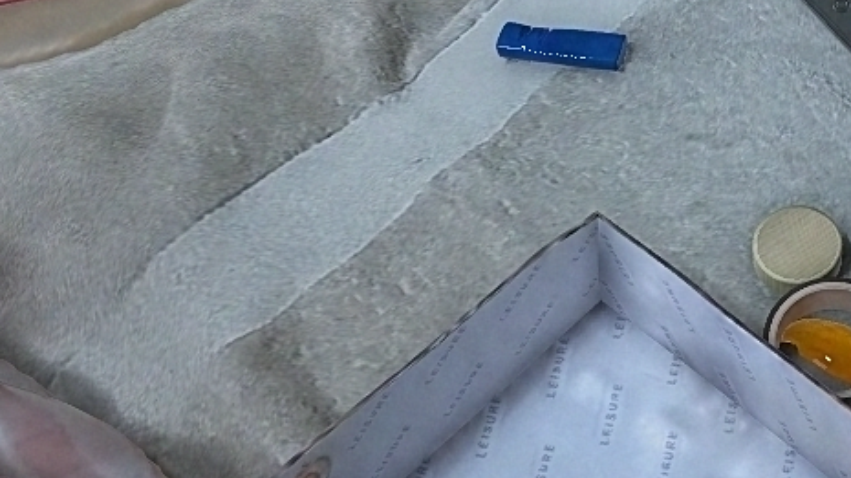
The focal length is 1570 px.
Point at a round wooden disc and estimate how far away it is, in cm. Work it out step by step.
Location: (780, 260)
Edges: (754, 261), (839, 230)
Apparent span = √((839 - 754)² + (261 - 230)²) = 90 px
Real span ≈ 3.3 cm
Depth = focal length × real span / apparent span = 1570 × 3.3 / 90 = 57.6 cm
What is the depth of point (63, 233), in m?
0.611
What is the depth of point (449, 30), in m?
0.645
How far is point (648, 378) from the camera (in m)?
0.558
